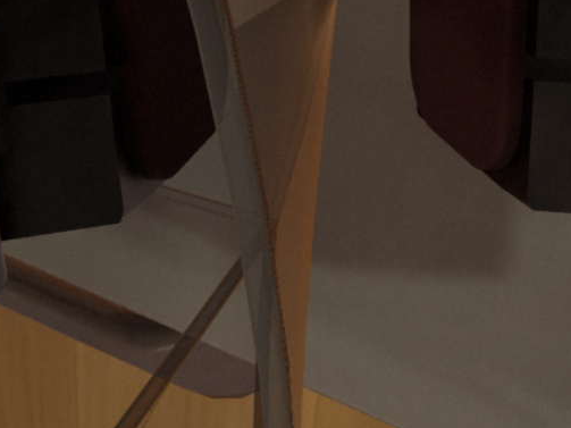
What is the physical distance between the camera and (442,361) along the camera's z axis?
0.29m

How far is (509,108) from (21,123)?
53 millimetres

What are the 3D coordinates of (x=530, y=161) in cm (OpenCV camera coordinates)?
(2.7, -0.6, 11.2)

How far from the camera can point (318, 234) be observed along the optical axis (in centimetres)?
29.3

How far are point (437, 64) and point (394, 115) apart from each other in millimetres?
136

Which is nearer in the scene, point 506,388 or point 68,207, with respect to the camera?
point 68,207

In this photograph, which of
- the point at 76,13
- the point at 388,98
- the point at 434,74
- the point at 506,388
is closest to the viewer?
the point at 76,13

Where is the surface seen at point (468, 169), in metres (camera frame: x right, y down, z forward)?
(0.047, -0.011, 0.261)

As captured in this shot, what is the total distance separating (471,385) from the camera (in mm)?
290

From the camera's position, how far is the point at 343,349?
12.10 inches

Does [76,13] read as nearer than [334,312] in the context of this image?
Yes

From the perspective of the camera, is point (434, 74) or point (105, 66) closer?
point (105, 66)

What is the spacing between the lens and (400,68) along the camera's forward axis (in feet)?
0.85

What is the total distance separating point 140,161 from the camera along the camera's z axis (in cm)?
11.6

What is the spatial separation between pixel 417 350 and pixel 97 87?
198 millimetres

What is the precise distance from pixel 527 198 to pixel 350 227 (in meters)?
0.17

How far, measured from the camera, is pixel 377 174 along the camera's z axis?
0.902ft

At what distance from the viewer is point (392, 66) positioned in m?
0.26

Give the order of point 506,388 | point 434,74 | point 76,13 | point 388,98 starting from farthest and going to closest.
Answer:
point 506,388
point 388,98
point 434,74
point 76,13

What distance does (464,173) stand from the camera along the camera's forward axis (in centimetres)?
26.2

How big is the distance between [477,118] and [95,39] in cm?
4.4

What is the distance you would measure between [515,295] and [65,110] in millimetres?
185

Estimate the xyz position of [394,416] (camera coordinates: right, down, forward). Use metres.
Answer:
(0.033, 0.062, 0.309)
